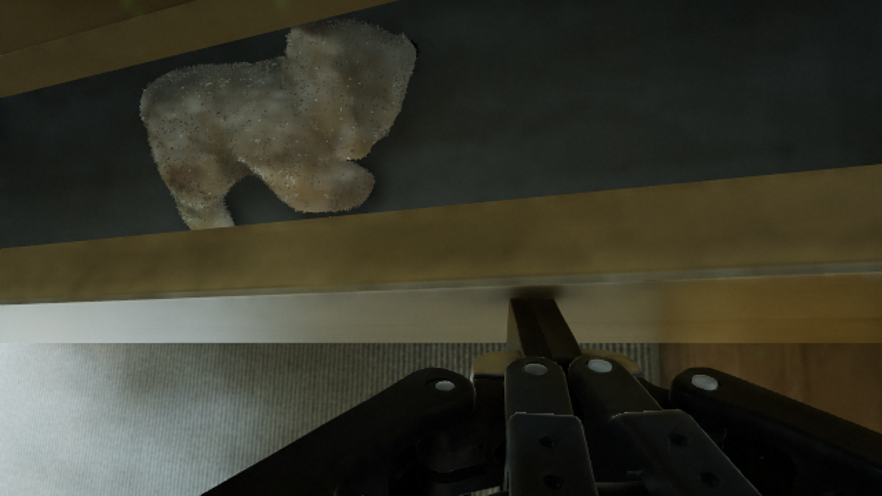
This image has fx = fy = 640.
Please report the left/right offset of the surface at (881, 320) from the gripper. Round it.
=> right: 11cm
In the wrist image, what vertical offset does the teddy bear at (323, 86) have from the end effector's pointing axis? Round it.
=> up: 5cm
Give me the side offset to the teddy bear, measured from the fingertips. Round it.
=> left: 8cm
